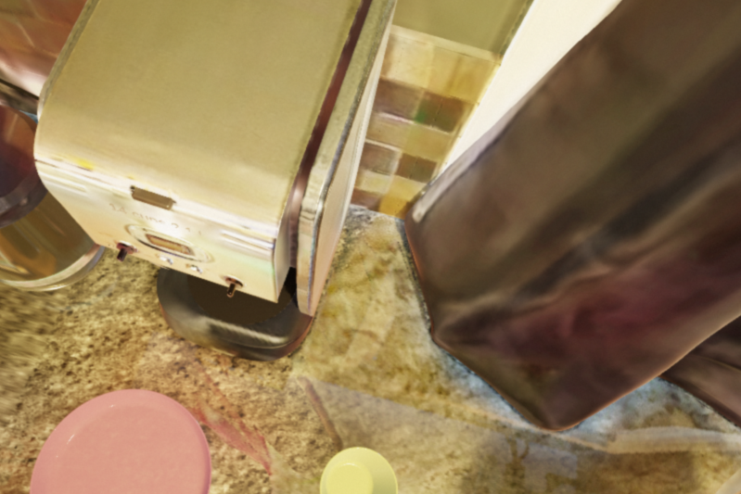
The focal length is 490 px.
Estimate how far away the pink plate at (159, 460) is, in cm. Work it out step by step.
True size ~ 18.5 cm
Edge pixels: (30, 483), (210, 483)
Size in the image = 210 - 30 = 180 px
Depth = focal length * true size / size in the image = 490 * 18.5 / 180 = 50.4 cm
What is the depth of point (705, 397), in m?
0.61
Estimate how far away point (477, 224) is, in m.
0.52
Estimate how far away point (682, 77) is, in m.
0.32
